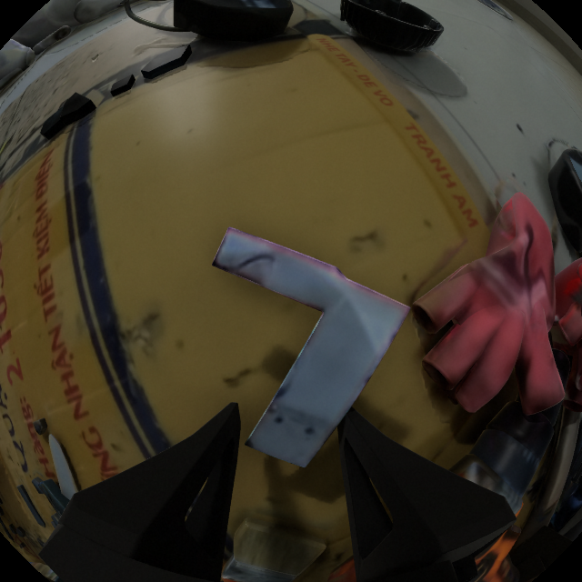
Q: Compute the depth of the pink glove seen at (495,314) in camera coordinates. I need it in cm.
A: 10.9cm.
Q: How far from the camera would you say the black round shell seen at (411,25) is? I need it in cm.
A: 14.6cm.
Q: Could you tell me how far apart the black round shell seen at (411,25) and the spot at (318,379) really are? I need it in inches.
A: 13.1in.
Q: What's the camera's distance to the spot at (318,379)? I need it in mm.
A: 89mm.
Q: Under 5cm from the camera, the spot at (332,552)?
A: No.
